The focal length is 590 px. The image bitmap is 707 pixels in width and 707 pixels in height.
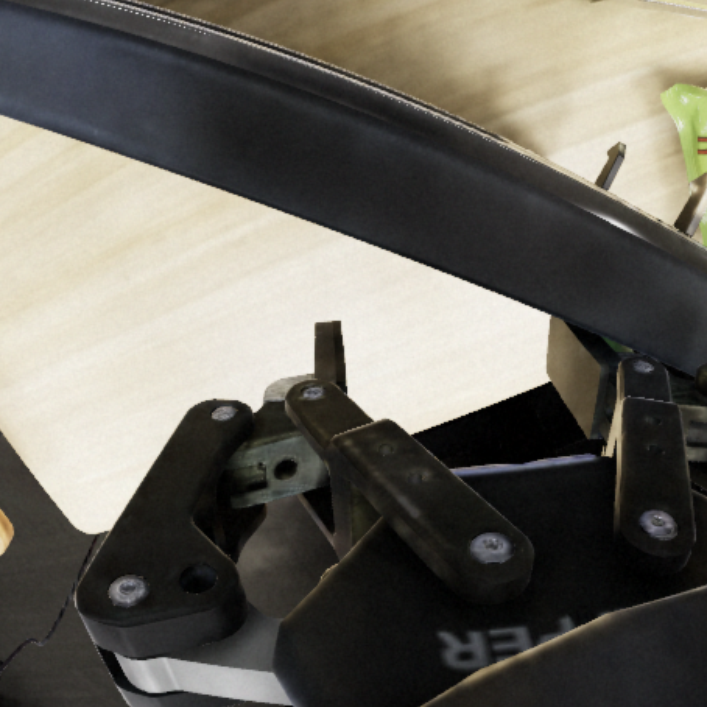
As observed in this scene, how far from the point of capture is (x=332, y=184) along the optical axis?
11.7 cm

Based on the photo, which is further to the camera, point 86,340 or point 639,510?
point 86,340

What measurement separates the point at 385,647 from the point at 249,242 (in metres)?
0.34

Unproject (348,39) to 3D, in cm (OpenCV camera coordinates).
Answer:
(-0.3, -19.1, 32.6)

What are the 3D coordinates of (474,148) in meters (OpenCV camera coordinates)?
(0.025, -0.041, 0.113)

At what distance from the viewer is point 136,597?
0.238ft

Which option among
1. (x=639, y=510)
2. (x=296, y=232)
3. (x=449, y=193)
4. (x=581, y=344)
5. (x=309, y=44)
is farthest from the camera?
(x=296, y=232)

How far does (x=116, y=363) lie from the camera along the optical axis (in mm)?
427

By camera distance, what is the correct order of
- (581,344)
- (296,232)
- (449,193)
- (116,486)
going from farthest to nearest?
(116,486) → (296,232) → (581,344) → (449,193)

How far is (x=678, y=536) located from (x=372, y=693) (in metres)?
0.05

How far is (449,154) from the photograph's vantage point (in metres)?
0.11

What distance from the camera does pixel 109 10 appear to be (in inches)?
3.86

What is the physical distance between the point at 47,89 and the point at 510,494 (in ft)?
0.40

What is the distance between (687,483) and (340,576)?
55mm

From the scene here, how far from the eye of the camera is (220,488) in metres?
0.12

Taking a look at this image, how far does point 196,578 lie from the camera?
0.08m

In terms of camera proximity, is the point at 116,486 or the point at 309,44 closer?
the point at 309,44

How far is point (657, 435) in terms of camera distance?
0.307ft

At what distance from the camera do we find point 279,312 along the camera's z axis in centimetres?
40.9

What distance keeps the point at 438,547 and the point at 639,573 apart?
30 mm

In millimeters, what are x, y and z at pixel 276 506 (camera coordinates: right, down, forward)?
(-179, 361, 1349)

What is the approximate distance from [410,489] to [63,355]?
0.41 meters
